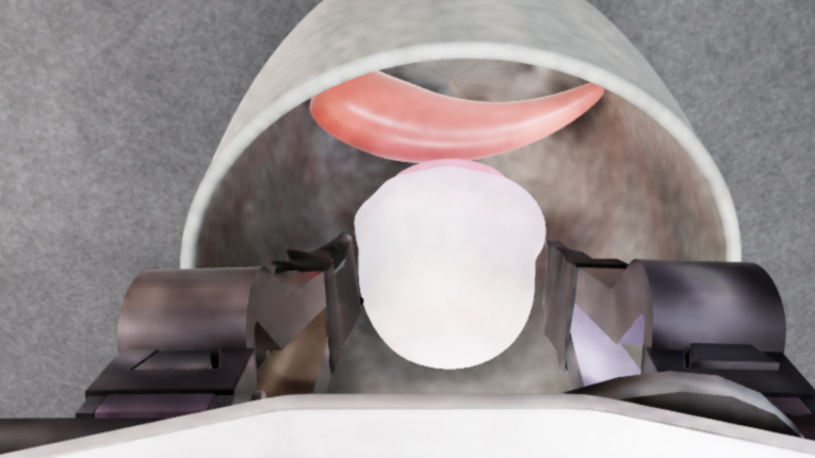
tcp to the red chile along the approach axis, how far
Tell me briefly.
20 mm ahead.

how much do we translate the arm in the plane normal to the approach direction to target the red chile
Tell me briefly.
Move the gripper 13 mm left and 28 mm up.

